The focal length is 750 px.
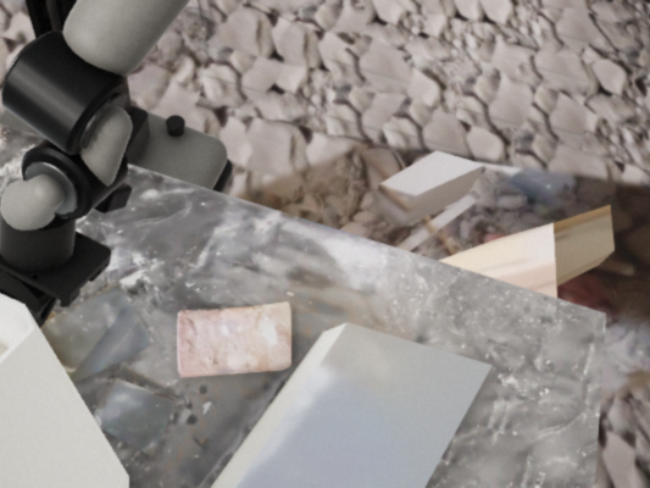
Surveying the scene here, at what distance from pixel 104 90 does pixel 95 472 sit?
30.1cm

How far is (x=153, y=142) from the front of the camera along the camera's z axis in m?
1.593

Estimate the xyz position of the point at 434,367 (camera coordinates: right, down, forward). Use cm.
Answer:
(10.2, 11.5, 69.9)

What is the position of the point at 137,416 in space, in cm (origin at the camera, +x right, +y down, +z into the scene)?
(-17.0, 15.6, 68.3)

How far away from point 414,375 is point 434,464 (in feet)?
0.266

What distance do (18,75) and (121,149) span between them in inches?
3.07

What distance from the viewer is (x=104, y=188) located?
0.529 m

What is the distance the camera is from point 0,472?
1.648ft

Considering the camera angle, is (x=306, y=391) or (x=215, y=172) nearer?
(x=306, y=391)

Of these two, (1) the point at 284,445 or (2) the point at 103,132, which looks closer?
(2) the point at 103,132

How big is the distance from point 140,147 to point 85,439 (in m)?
1.074

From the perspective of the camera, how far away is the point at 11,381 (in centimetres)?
47.9

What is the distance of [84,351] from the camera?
2.309 ft

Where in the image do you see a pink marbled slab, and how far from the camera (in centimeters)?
[268, 331], 73.3 centimeters

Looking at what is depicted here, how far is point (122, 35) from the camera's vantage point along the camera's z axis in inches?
18.79

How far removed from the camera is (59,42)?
18.93 inches

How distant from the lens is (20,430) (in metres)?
0.502

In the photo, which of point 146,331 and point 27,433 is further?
point 146,331
